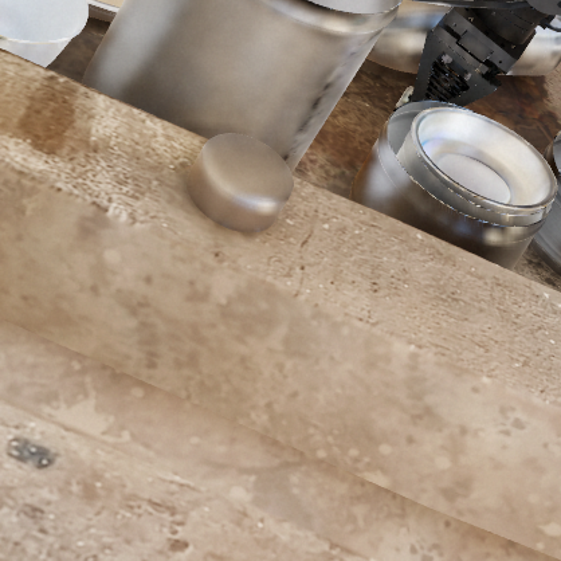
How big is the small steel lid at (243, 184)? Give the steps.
True span: about 6.4 cm
Endpoints: (196, 158), (282, 207)
Span in the image = sqrt((282 - 196)^2 + (207 - 158)^2) = 99 px
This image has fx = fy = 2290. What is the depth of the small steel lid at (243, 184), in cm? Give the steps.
Distance from the camera = focal length * true span / span in the image = 2290 * 6.4 / 99 = 148.0 cm
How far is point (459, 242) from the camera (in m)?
1.650
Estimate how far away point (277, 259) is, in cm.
148.1
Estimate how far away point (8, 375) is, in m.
1.455
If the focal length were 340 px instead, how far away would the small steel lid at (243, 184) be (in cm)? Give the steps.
Distance from the camera = focal length * true span / span in the image = 340 * 6.4 / 99 = 22.0 cm
